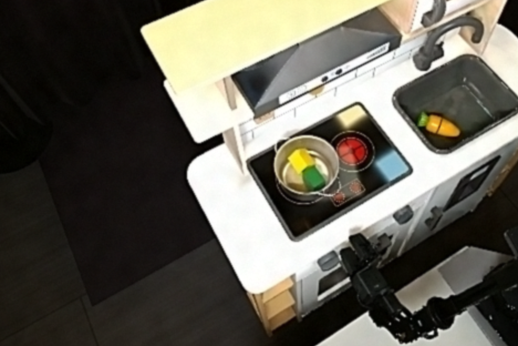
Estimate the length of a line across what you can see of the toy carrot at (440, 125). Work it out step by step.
Actual span ≈ 9.3 cm
Opposite edges: (418, 118), (460, 132)
Apparent span = √((460 - 418)² + (132 - 118)²) = 44 px
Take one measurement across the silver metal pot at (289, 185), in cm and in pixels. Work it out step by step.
Actual span ≈ 12.4 cm
Opposite edges: (274, 169), (339, 166)
Apparent span = √((339 - 274)² + (169 - 166)²) = 65 px
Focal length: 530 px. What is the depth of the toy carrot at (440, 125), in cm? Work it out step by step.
Distance = focal length · actual span / apparent span = 530 · 9.3 / 44 = 112.0 cm
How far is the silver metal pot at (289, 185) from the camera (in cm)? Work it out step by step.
Distance = focal length · actual span / apparent span = 530 · 12.4 / 65 = 101.1 cm
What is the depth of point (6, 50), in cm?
149.0
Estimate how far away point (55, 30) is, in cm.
152.5
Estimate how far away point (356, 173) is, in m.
1.043
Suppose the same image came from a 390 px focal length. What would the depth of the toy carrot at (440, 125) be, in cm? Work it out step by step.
Distance = focal length · actual span / apparent span = 390 · 9.3 / 44 = 82.4 cm
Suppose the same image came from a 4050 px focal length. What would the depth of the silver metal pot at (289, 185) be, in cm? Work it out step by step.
Distance = focal length · actual span / apparent span = 4050 · 12.4 / 65 = 772.6 cm
